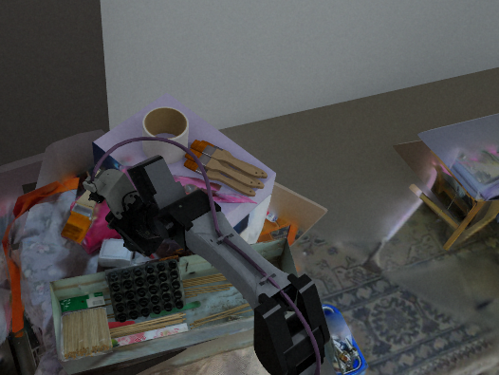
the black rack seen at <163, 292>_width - 14 centimeters
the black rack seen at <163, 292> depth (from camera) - 134 centimeters
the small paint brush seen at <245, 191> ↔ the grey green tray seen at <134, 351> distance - 35 centimeters
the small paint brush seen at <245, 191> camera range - 134 centimeters
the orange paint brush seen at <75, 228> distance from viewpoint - 129 centimeters
